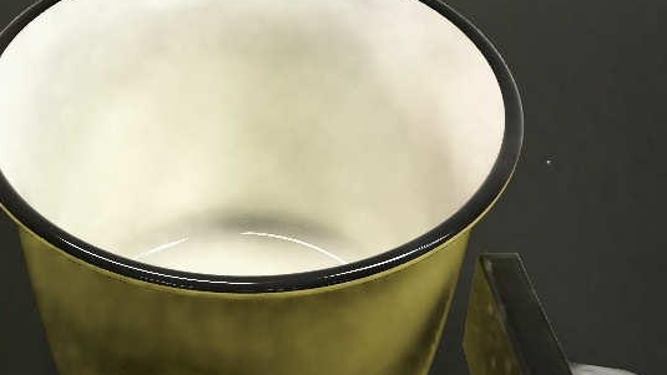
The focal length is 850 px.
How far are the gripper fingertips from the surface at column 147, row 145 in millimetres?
52 mm

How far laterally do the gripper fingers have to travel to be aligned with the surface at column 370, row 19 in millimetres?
29 mm right

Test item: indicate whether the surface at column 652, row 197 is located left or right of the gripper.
right

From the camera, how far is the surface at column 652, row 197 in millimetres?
259 mm

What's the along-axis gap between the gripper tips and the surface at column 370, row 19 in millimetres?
41 mm

